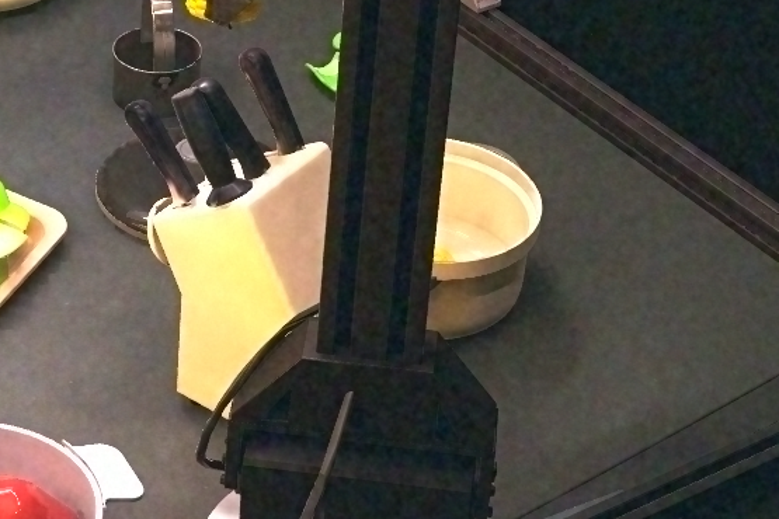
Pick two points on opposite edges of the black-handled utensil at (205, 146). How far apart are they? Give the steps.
Physical span ≈ 5.7 cm
Edges: (178, 92), (232, 201)
Apparent span = √((232 - 178)² + (201 - 92)²) = 122 px
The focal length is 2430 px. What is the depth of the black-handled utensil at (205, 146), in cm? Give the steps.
Depth = focal length × physical span / apparent span = 2430 × 5.7 / 122 = 113.5 cm
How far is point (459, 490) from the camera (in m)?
0.922
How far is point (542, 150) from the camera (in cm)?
142.3
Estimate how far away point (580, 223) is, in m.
1.362
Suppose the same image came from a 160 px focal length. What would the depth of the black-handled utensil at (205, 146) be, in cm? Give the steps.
Depth = focal length × physical span / apparent span = 160 × 5.7 / 122 = 7.5 cm
